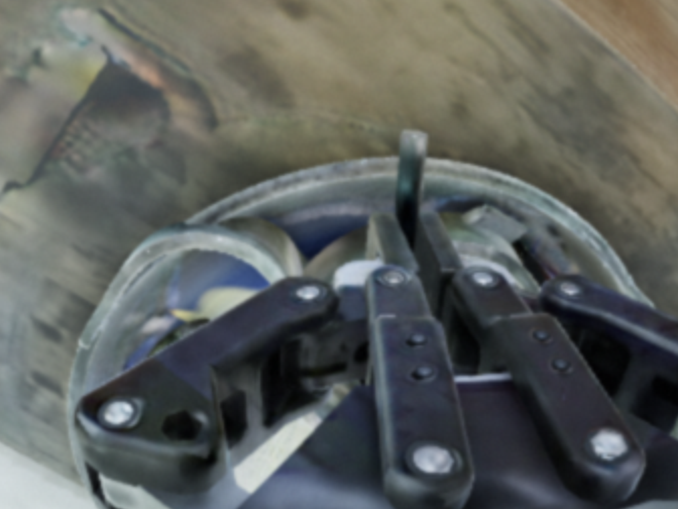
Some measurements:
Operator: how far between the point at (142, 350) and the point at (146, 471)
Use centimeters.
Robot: Around 19 cm
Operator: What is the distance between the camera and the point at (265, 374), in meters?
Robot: Around 0.13 m
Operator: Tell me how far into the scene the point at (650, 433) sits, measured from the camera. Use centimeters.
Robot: Around 9 cm
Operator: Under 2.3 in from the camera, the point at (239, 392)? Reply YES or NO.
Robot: NO
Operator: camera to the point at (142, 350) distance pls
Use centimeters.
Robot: Around 26 cm
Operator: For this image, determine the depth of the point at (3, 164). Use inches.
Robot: Around 10 in
